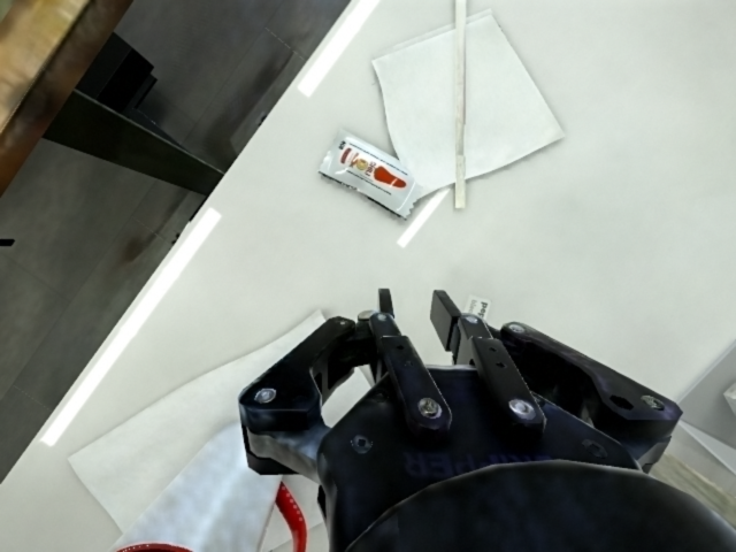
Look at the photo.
Q1. Relative move from jaws to the stir stick near (461, 143), in centimeters? Answer in a sentence.
A1. In gripper coordinates, the offset from the fingertips to the stir stick near (461, 143) is 5.5 cm right, 10.6 cm up and 9.5 cm forward.

Q2. Vertically, in the gripper's view, how far is the small white red packet near (358, 167) from the jaws' center line, in centimeters? Answer in a sentence.
A2. In the gripper's frame, the small white red packet near (358, 167) sits relative to its pointing line, up or down, at 8.6 cm up.

Q3. Gripper needs to face the surface at (269, 178). What's the shift across and up/down, in centimeters? Answer in a sentence.
A3. The alignment correction needed for the surface at (269, 178) in the tool frame is 11.3 cm left and 7.7 cm up.

